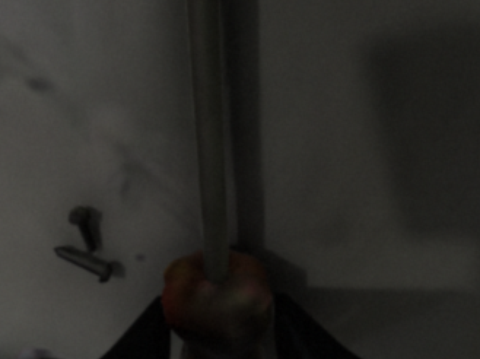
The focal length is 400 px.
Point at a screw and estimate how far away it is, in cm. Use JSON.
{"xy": [105, 276], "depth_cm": 10.5}
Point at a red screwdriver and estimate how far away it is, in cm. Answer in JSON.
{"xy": [232, 283], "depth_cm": 8.9}
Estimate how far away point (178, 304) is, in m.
0.087
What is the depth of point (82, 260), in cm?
10.6
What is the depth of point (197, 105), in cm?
7.2
